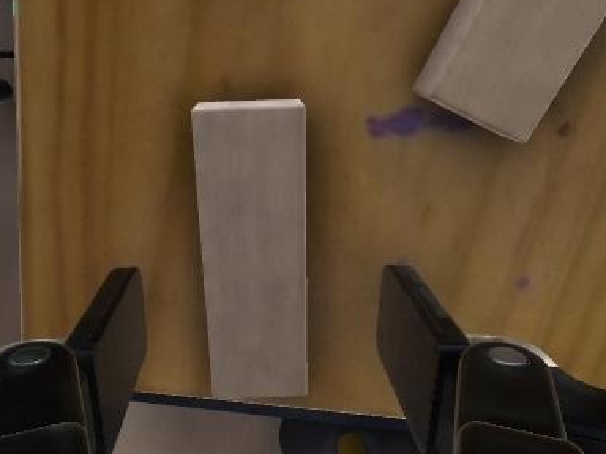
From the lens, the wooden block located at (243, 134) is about 12.1 cm away.
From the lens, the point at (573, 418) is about 7.4 cm away.
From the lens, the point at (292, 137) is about 12.2 cm away.
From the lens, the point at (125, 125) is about 13.2 cm away.
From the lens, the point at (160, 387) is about 15.6 cm away.
